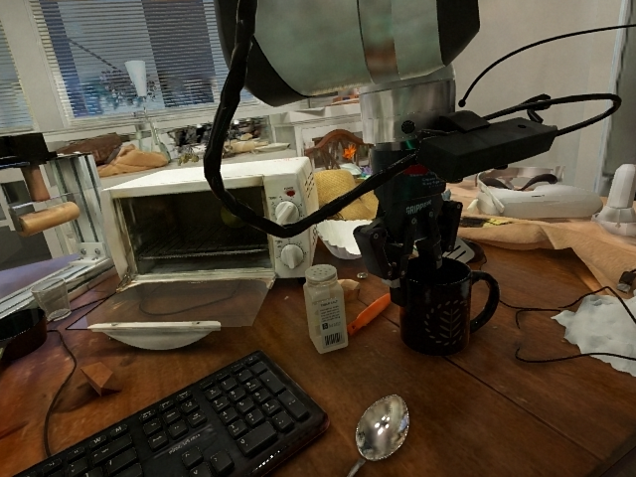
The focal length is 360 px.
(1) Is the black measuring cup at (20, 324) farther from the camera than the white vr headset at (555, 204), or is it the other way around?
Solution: I'd go with the white vr headset.
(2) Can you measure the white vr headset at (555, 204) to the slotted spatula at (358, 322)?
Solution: ~575 mm
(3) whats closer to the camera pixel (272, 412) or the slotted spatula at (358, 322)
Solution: Should be pixel (272, 412).
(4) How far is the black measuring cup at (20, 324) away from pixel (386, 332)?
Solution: ~581 mm
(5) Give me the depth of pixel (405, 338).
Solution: That's 453 mm.
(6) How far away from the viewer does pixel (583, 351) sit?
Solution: Around 420 mm.
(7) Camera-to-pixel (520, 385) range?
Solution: Looks like 387 mm.
